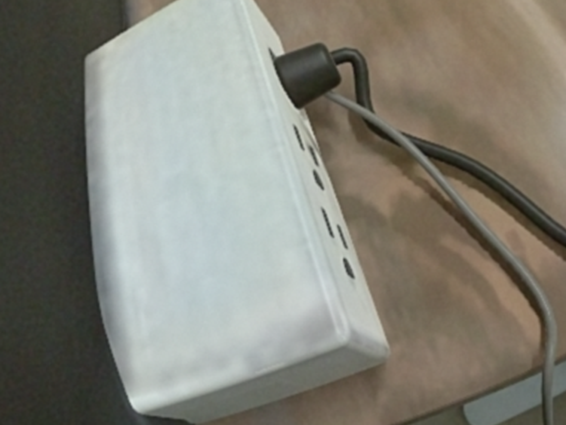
pixel 231,419 depth estimate	17.4 cm.
the white power strip @ 187,190 depth (from camera)	15.4 cm.
depth at pixel 438,51	19.5 cm.
pixel 64,5 camera depth	21.2 cm.
camera range to pixel 384,165	18.7 cm.
dist the white power strip @ 187,190 to pixel 64,5	12.0 cm.
